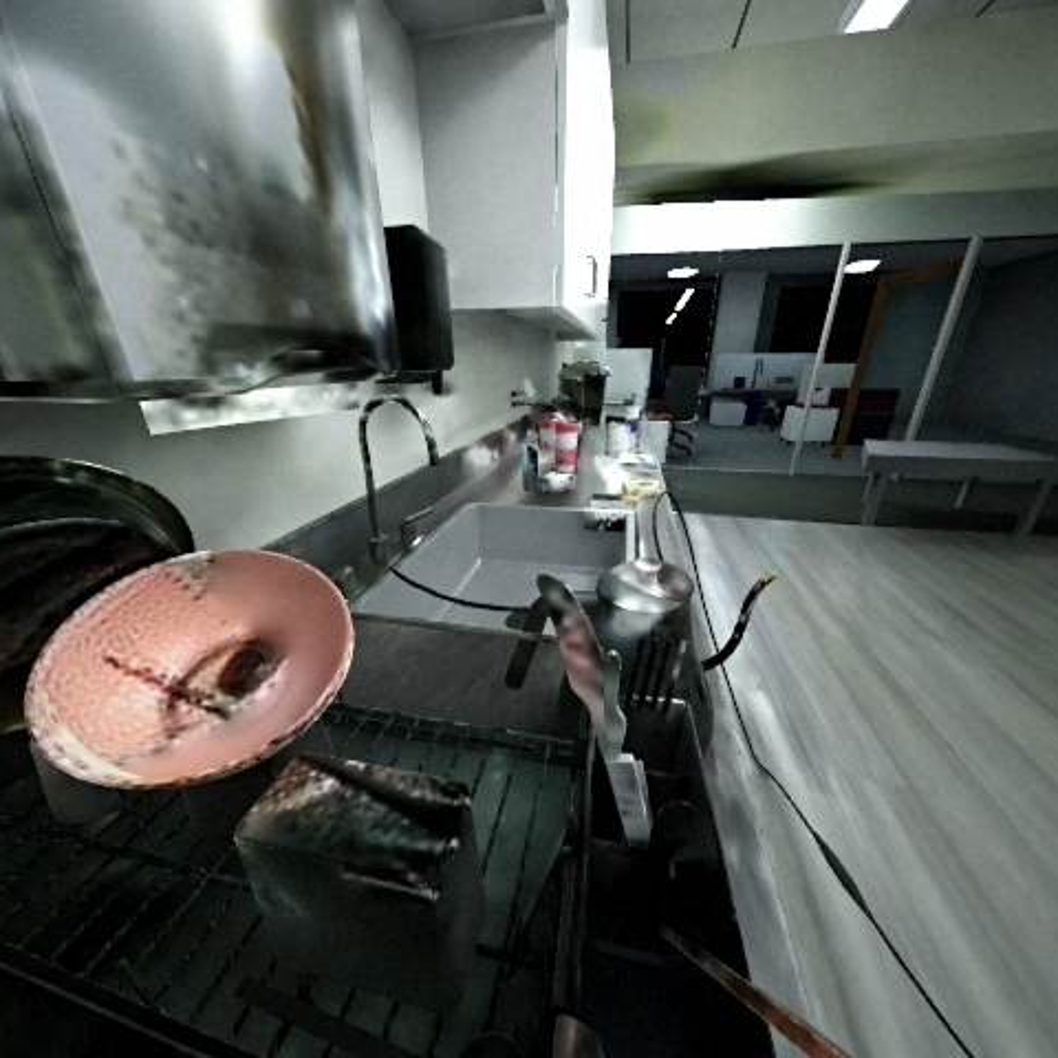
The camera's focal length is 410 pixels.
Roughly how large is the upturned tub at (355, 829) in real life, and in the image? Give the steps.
Real size ~ 12.8 cm
Edges: (236, 842), (486, 907)
Size in the image = sqrt((486 - 236)**2 + (907 - 842)**2) = 258 px
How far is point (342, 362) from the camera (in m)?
0.390
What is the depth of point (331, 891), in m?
0.175
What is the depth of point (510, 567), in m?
1.067
